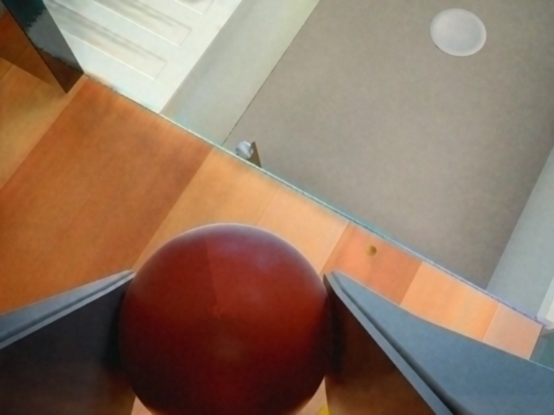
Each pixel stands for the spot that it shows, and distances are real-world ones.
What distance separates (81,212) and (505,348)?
0.161 metres

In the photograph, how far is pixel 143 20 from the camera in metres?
0.252

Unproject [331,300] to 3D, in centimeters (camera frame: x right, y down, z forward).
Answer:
(0.8, 1.3, 8.4)

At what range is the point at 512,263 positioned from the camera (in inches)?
11.25

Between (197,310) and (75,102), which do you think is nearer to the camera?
(197,310)

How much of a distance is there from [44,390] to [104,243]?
16.4 centimetres

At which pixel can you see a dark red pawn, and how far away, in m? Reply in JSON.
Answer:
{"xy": [223, 333], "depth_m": 0.072}

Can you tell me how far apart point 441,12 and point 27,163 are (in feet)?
0.846

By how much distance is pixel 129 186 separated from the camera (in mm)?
226

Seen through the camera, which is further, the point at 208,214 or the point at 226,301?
the point at 208,214

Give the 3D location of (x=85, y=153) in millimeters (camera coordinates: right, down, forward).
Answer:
(-74, -21, 230)

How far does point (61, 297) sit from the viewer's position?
0.072 meters

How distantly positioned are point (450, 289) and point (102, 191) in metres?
0.134

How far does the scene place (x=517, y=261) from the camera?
0.279m

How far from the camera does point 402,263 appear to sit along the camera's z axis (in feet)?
0.716

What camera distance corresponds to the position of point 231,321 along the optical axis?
0.072 meters

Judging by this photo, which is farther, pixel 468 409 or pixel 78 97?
pixel 78 97

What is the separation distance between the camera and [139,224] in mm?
222
